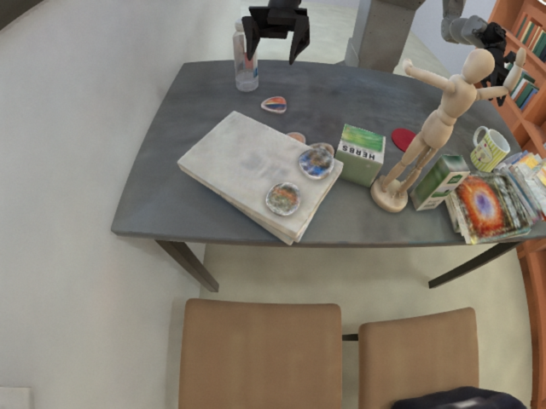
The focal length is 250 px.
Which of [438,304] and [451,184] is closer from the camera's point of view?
[451,184]

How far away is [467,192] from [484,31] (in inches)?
18.87

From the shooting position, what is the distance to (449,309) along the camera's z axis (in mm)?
1019

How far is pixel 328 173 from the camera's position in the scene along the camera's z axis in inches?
14.93

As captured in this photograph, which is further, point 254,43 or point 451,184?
point 254,43

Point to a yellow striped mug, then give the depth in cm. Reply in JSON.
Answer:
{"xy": [479, 157], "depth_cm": 49.4}

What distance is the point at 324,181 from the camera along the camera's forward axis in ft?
1.25

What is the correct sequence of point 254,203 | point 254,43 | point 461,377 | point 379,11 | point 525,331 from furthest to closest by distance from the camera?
1. point 525,331
2. point 379,11
3. point 461,377
4. point 254,43
5. point 254,203

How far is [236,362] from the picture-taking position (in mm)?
560

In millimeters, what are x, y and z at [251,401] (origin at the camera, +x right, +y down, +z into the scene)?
(-55, 500, 507)

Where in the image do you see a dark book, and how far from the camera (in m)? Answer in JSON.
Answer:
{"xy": [504, 214], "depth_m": 0.388}

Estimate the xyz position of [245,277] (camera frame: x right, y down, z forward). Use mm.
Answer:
(-126, 332, 1120)

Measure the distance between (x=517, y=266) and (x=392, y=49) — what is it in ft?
5.23

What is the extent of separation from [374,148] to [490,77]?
413mm

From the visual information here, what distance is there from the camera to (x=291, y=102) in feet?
1.95

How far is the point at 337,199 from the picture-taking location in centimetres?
45.6

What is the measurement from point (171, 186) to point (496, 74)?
0.80 metres

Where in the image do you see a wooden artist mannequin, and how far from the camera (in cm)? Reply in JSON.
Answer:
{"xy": [391, 198], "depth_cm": 44.0}

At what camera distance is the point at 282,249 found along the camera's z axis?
1193 millimetres

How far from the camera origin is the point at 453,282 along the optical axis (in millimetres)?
1092
